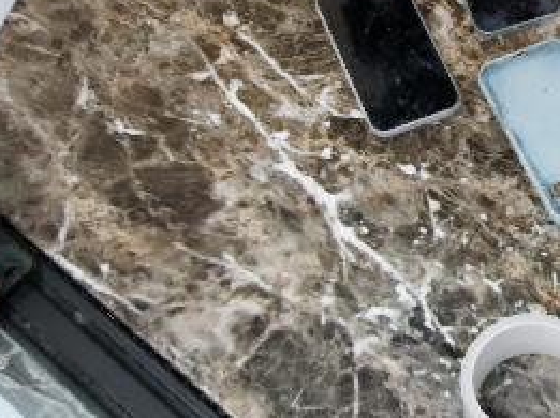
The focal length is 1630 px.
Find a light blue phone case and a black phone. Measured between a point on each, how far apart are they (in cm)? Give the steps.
Light blue phone case: pixel (543, 123), depth ~ 119.1 cm
Black phone: pixel (367, 20), depth ~ 125.7 cm
Offset across the image ~ 14.9 cm
Depth offset = 125.7 - 119.1 = 6.6 cm
Straight-line distance = sqrt(offset across the image**2 + depth offset**2) = sqrt(14.9**2 + 6.6**2) = 16.3 cm
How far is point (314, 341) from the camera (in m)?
1.116
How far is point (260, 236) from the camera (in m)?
1.169
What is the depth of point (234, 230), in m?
1.174
